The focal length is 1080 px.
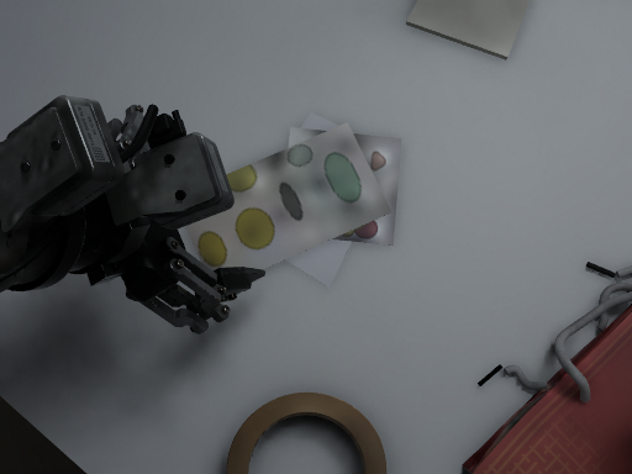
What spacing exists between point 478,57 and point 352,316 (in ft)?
0.694

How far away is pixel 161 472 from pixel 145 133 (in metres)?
0.261

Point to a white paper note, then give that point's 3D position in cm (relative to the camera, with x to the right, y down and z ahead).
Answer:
[312, 263], at (-0.2, 1.8, 73.5)

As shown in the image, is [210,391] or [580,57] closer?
[210,391]

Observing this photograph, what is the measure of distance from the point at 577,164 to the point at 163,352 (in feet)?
1.039

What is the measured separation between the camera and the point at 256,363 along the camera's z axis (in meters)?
0.721

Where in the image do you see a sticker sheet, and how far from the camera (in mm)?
[380,146], 755 mm

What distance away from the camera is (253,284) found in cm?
73.4

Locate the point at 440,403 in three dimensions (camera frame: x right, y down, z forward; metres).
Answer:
(0.083, 0.111, 0.719)

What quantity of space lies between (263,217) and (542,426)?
23.1 centimetres

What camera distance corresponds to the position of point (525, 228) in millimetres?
750

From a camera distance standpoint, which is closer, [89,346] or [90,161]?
[90,161]

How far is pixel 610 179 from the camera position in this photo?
761 mm

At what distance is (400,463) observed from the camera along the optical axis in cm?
70.8

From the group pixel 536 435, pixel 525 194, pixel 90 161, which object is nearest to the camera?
pixel 90 161

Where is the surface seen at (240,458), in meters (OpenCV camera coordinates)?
(-0.048, 0.140, 0.681)

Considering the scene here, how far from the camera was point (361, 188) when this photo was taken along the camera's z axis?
0.745 m

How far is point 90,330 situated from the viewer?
2.370 feet

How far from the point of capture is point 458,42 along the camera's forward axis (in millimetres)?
779
